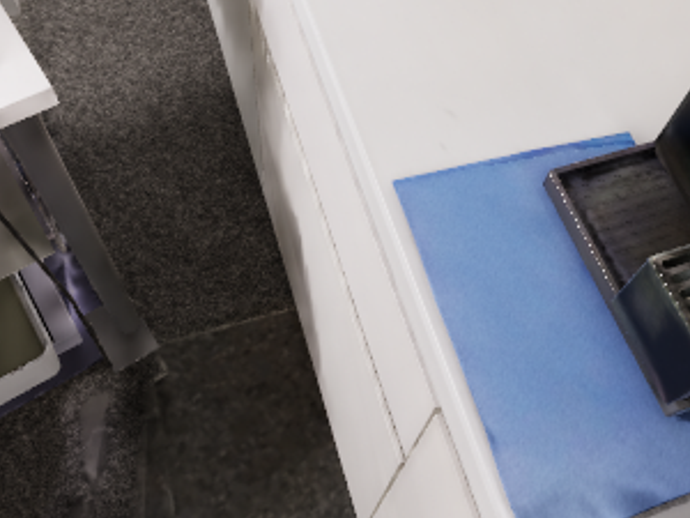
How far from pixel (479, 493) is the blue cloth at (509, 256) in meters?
0.150 m
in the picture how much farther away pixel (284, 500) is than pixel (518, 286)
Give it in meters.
0.808 m
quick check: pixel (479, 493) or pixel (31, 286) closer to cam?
pixel (479, 493)
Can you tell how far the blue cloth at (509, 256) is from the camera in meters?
0.496 m
